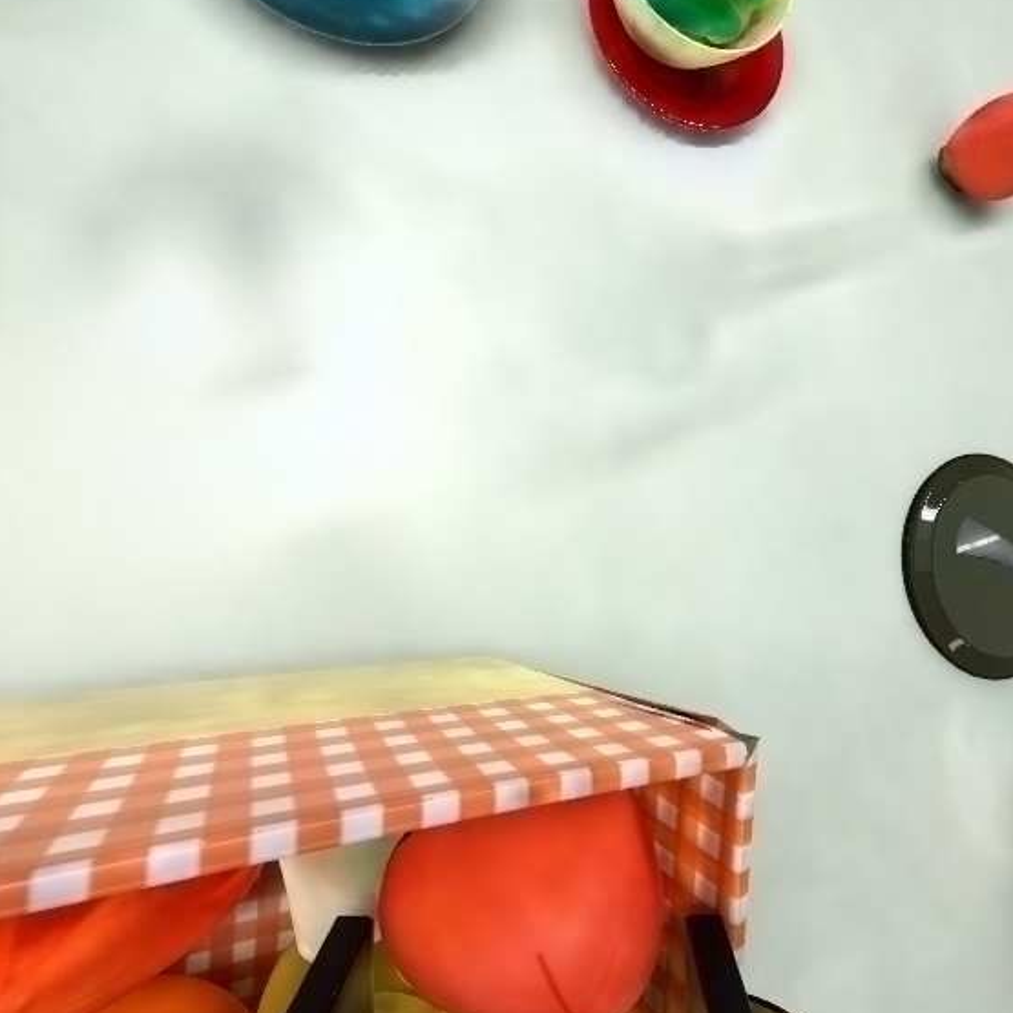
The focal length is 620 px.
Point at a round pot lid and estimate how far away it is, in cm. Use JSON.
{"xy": [962, 583], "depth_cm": 29.4}
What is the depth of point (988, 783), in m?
0.30
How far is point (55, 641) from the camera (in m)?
0.18
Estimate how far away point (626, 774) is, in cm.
10.3
